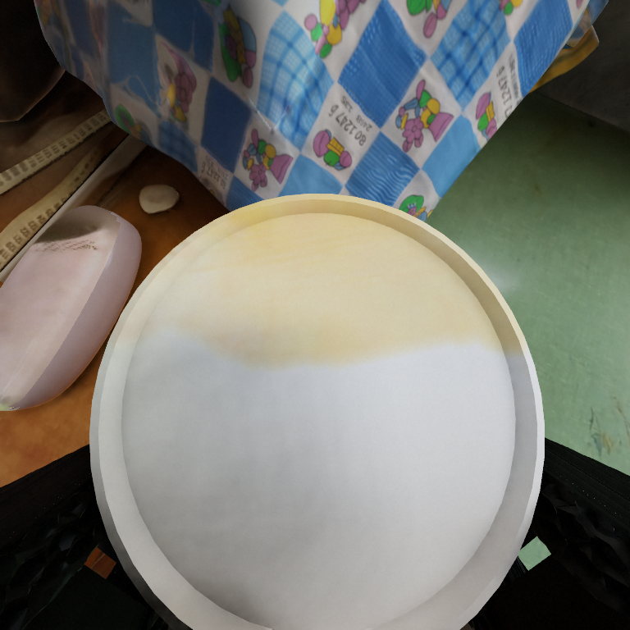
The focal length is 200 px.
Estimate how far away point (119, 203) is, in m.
0.234
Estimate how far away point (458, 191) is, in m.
0.219
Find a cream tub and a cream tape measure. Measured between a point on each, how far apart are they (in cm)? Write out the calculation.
Cream tub: at (296, 391), depth ~ 3.9 cm
Cream tape measure: at (39, 216), depth ~ 22.5 cm
Difference across the image ~ 33.2 cm
Depth difference = 22.5 - 3.9 = 18.6 cm
Distance = sqrt(difference across the image**2 + depth difference**2) = sqrt(33.2**2 + 18.6**2) = 38.1 cm
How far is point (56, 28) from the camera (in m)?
0.174
